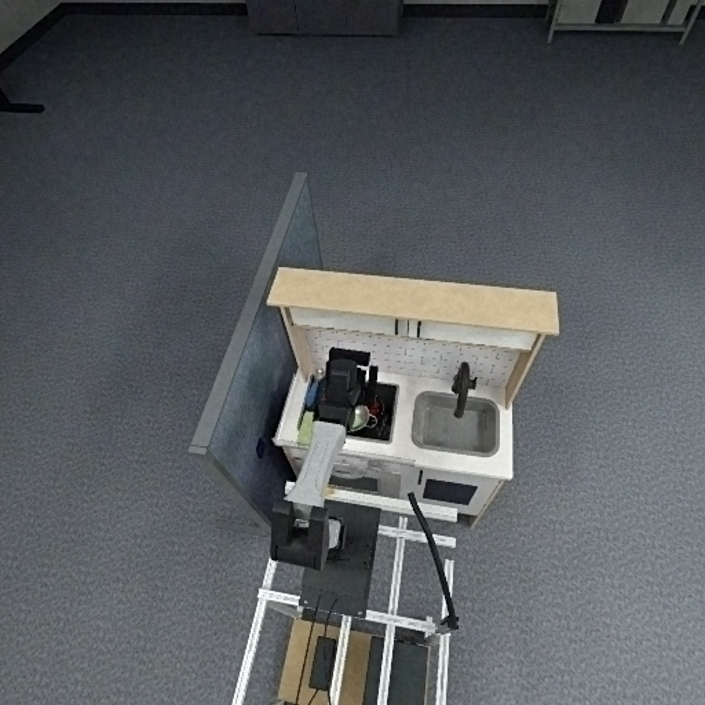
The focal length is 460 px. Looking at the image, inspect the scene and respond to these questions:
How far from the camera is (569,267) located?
2.468 metres

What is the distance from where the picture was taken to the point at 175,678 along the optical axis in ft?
5.168

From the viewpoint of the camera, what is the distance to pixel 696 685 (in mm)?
1480

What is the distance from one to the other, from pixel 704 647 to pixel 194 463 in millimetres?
1963

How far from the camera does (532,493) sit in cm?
183.8

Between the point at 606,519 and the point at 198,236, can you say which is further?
the point at 198,236

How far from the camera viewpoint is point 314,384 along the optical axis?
141.2 centimetres

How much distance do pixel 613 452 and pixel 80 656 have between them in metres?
2.151

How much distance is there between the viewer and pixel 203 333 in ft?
7.794

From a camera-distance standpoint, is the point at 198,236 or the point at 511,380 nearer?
the point at 511,380

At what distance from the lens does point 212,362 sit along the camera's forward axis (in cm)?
227.4

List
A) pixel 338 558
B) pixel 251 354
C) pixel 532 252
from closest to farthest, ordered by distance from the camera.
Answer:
pixel 338 558
pixel 251 354
pixel 532 252

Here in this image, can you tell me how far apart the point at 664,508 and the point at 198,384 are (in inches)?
79.73

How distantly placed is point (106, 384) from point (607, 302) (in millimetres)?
2508

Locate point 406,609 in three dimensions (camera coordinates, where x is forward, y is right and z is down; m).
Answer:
(1.645, 0.193, 0.912)

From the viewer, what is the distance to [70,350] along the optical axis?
236.9 centimetres

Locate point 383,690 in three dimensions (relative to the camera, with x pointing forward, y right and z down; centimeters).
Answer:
(102.3, 6.8, 74.7)

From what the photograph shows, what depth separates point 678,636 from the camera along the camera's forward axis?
61.12 inches

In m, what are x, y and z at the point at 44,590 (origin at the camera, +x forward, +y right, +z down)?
(1.753, -1.164, 0.898)

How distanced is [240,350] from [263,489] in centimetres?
56.1

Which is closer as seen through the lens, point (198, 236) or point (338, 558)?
point (338, 558)

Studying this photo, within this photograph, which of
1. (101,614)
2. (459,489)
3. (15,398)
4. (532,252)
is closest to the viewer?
(459,489)

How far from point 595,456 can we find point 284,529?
1.594 meters
